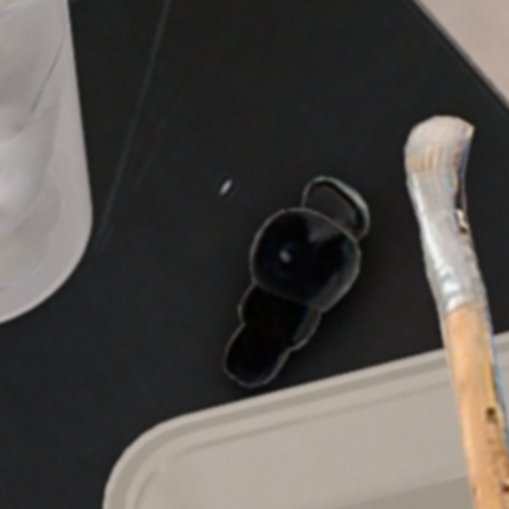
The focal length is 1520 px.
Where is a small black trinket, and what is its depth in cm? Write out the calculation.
Position in the image: (292, 244)
Edges: (223, 360), (356, 192)
Apparent size = √((356 − 223)² + (360 − 192)²) = 214 px
True size ≈ 5.1 cm
Depth = focal length × true size ÷ apparent size = 1520 × 5.1 ÷ 214 = 36.2 cm
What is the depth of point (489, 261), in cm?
36.4
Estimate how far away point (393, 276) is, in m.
0.366
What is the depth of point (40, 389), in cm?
36.5
